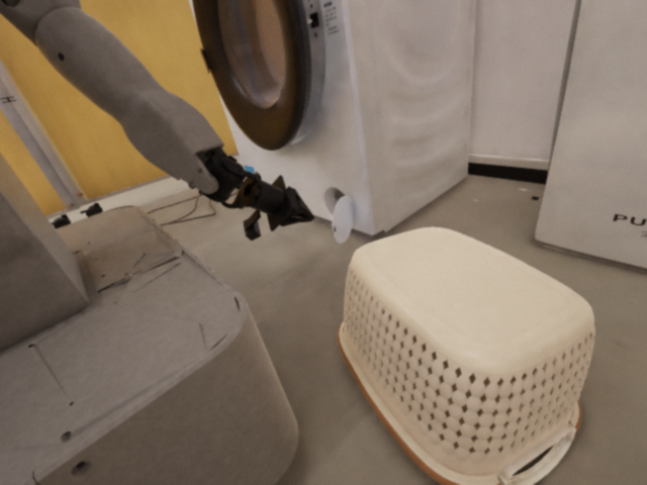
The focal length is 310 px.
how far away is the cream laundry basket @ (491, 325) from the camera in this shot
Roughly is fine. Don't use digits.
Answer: twenty-eight centimetres
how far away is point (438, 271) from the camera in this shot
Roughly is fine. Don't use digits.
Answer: thirty-six centimetres
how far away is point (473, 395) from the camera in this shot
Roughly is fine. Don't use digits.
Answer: twenty-five centimetres
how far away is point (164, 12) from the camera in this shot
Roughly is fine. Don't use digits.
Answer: one hundred twenty-four centimetres
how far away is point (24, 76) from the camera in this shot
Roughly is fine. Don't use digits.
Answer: one hundred nine centimetres
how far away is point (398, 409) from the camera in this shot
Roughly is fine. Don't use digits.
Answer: thirty-four centimetres
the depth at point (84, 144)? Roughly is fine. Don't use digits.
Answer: one hundred twenty-four centimetres
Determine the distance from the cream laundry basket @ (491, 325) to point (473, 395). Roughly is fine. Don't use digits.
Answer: six centimetres
